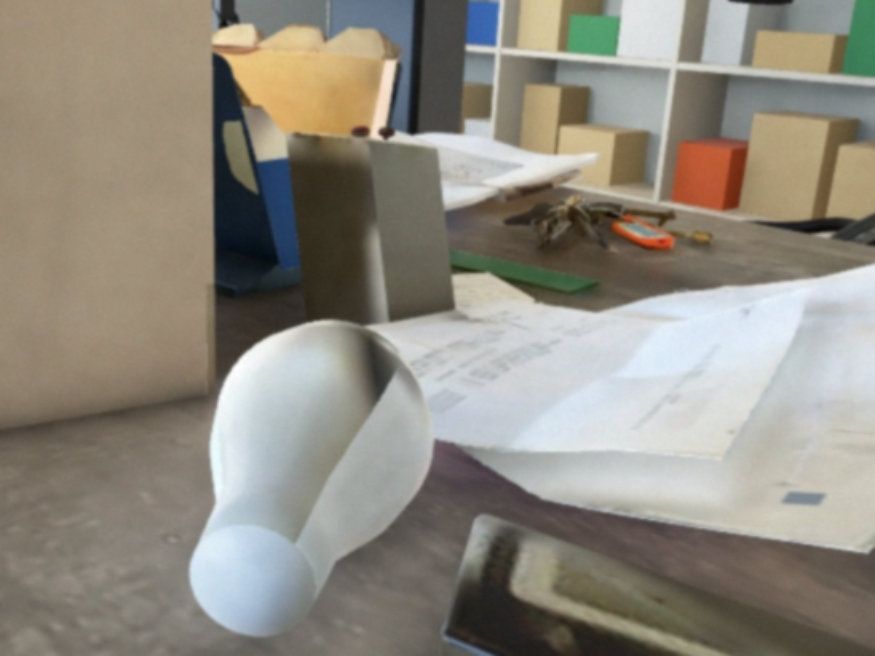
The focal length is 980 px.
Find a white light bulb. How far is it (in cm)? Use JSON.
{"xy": [329, 399], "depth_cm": 22.7}
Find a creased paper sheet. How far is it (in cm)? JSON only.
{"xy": [641, 403], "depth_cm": 29.1}
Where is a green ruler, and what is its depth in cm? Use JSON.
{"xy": [483, 265], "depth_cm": 55.3}
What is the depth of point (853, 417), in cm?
29.7
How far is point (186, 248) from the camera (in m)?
0.338
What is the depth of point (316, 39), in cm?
56.4
